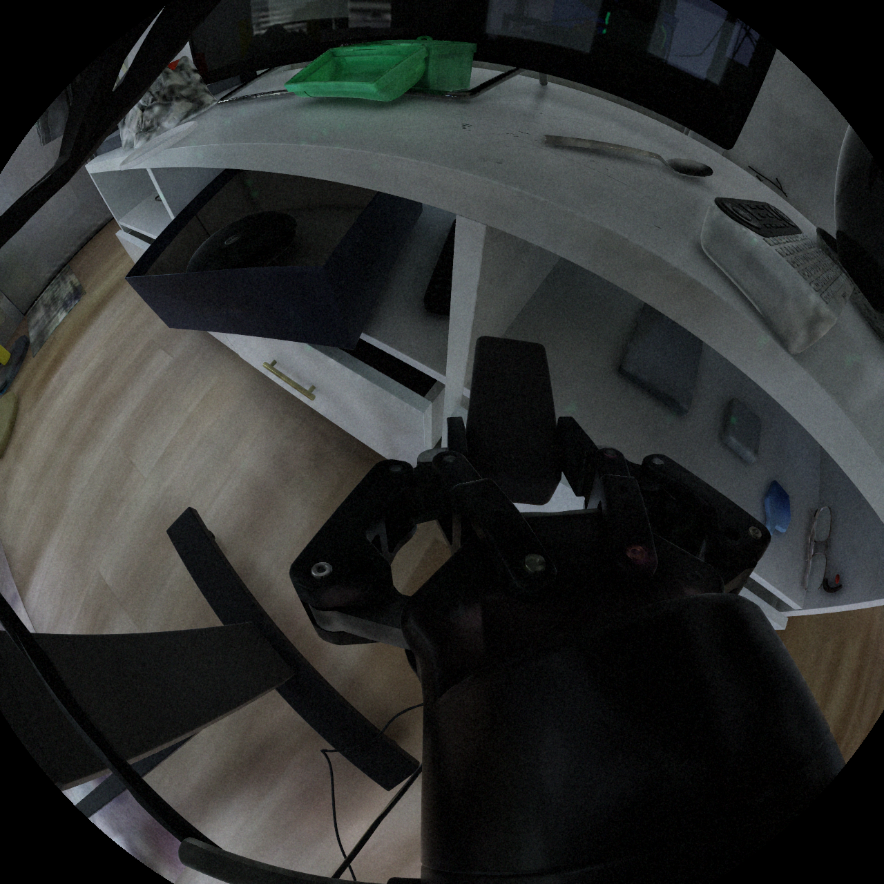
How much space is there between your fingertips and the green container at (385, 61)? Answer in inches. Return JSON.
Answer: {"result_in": 15.3}
